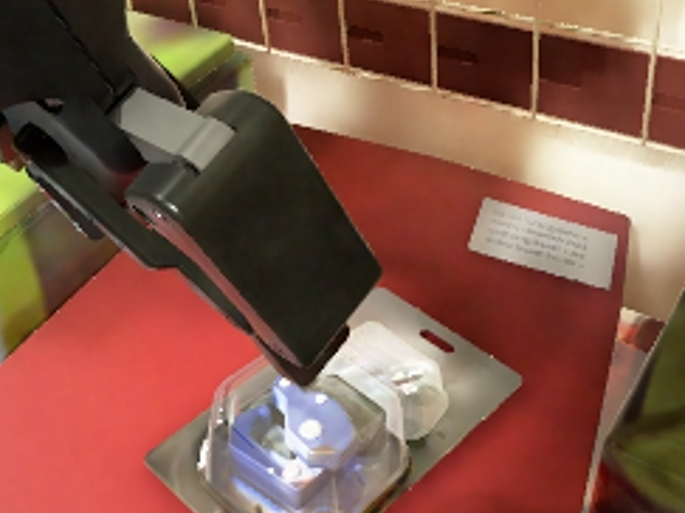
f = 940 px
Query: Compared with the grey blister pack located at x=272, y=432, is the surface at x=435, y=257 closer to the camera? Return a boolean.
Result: false
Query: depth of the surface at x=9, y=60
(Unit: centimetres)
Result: 15.6 cm
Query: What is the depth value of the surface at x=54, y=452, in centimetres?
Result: 35.4 cm
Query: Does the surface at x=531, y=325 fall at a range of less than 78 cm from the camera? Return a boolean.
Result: true
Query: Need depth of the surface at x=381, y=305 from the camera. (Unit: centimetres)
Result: 41.2 cm
